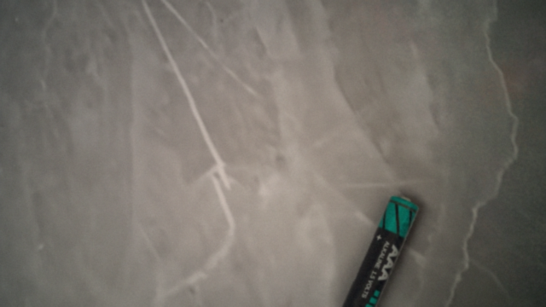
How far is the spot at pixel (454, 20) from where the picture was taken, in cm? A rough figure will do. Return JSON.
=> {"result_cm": 21}
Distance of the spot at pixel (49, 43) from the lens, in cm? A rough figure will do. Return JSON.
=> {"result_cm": 20}
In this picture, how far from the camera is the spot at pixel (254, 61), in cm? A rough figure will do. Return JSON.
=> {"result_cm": 21}
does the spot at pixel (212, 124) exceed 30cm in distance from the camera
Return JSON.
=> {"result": false}
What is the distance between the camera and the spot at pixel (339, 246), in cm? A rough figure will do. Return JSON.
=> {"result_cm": 20}
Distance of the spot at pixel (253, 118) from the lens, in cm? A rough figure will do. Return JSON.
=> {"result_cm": 20}
